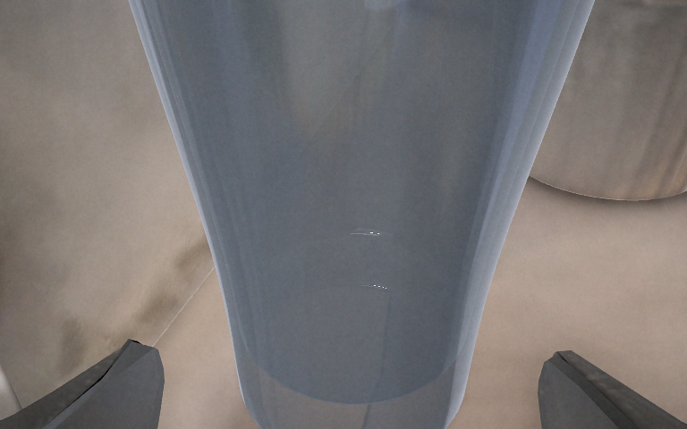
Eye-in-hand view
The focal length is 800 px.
The spot at (555,285) is at a depth of 21 centimetres.
The spot at (25,188) is at a depth of 14 centimetres.
The spot at (155,381) is at a depth of 14 centimetres.
The spot at (534,257) is at a depth of 22 centimetres.
The spot at (206,407) is at a depth of 18 centimetres.
The spot at (624,15) is at a depth of 19 centimetres.
Relative to the camera, the spot at (624,261) sits at a depth of 21 centimetres.
